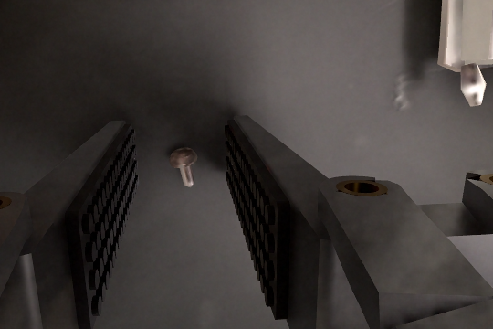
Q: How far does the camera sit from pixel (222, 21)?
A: 136mm
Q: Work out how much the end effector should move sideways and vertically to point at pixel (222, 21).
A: 13mm to the right / 39mm up
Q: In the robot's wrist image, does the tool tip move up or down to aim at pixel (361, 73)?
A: up
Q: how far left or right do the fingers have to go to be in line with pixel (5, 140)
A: 56mm to the left
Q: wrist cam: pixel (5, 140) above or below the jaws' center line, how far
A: 3mm up
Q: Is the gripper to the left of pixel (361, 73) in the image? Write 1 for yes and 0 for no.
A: 1
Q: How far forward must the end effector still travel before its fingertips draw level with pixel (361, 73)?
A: 11mm
